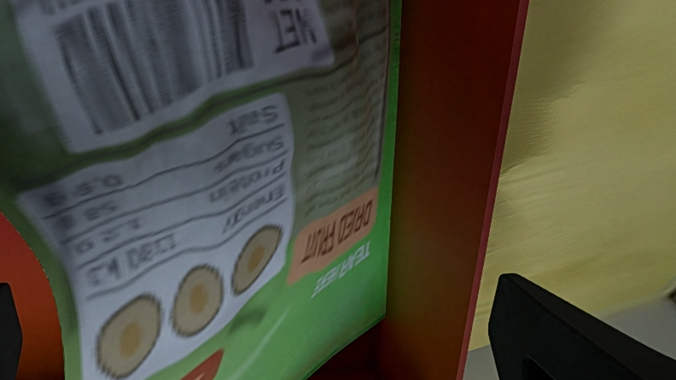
how to center the jaws on the green food package? left or right, up or down, how much
I need it in millimetres.
=> 5 mm left, 15 mm up.
What do the fingertips have to move, sideways, up/down and forward/back, to reach the spot at pixel (x=335, y=77) (millimetres)?
=> 19 mm right, 23 mm up, 50 mm forward.
